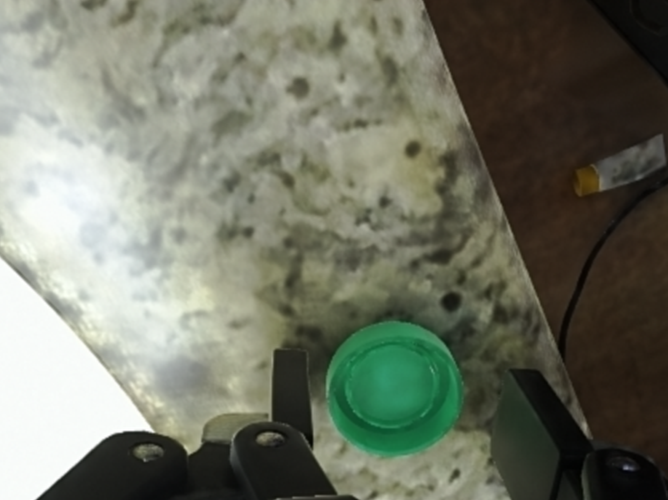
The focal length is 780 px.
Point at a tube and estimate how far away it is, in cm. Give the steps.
Position in the image: (638, 157)
Endpoints: (572, 183), (664, 152)
Span in the image = √((664 - 572)² + (183 - 152)²) = 97 px
Physical span ≈ 12.0 cm
Depth = focal length × physical span / span in the image = 780 × 12.0 / 97 = 96.5 cm
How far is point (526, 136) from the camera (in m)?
0.974
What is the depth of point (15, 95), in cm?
15.8
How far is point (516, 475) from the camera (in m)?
0.153
